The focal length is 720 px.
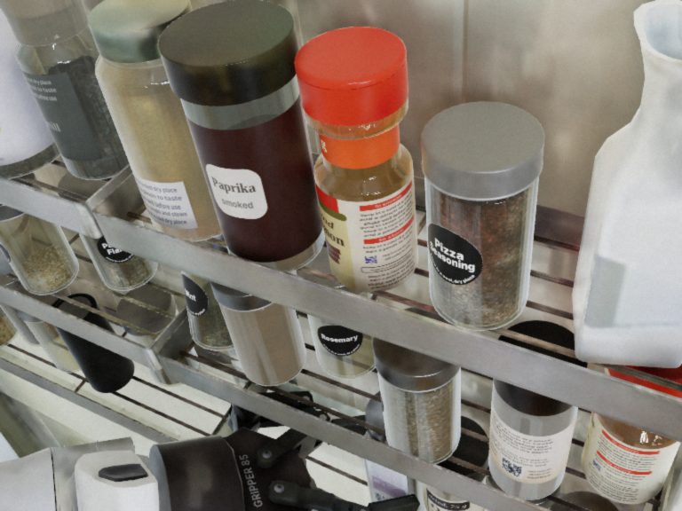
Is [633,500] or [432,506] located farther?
[432,506]

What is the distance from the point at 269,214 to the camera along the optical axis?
1.055 ft

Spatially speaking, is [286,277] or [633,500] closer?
[286,277]

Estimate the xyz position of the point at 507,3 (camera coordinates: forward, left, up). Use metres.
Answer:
(0.282, -0.065, 0.099)

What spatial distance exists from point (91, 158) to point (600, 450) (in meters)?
0.32

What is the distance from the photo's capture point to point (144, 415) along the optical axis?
83.8 centimetres

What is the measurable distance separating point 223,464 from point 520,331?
200 millimetres

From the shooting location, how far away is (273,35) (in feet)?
0.91

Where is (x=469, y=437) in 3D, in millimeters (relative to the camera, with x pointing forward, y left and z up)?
(439, -78, -112)

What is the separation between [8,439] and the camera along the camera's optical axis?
1.35 meters

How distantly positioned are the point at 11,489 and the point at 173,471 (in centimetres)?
8.6

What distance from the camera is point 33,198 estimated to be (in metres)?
0.41

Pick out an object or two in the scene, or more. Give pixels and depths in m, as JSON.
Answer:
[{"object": "red lid spice jar", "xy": [371, 215], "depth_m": 0.305}, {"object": "grey lid jar", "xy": [472, 147], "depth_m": 0.258}]

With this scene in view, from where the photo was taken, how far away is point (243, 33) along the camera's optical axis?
28.3 centimetres

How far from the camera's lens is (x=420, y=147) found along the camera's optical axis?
0.35 metres

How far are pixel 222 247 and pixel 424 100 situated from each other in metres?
0.16

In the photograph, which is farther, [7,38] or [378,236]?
[7,38]

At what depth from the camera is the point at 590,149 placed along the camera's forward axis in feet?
1.01
